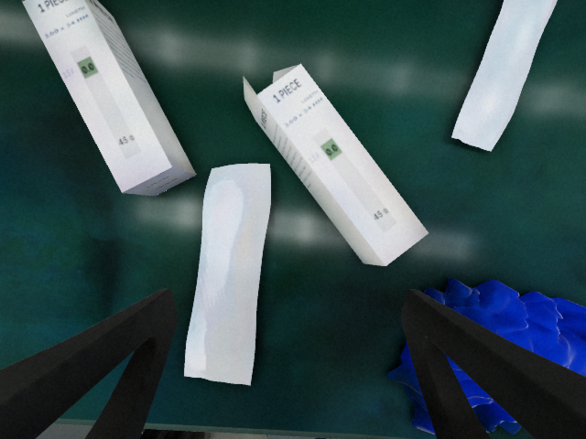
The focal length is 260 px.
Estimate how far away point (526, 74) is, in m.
0.230
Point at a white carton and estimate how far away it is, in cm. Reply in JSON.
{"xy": [92, 67], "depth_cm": 19.8}
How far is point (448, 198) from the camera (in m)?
0.244
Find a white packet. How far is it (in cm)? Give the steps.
Location: (231, 202)
Opposite edges: (216, 381), (240, 163)
Apparent span = √((240 − 216)² + (381 − 163)²) = 219 px
Physical span ≈ 18.2 cm
Depth = focal length × physical span / apparent span = 260 × 18.2 / 219 = 21.6 cm
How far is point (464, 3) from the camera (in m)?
0.249
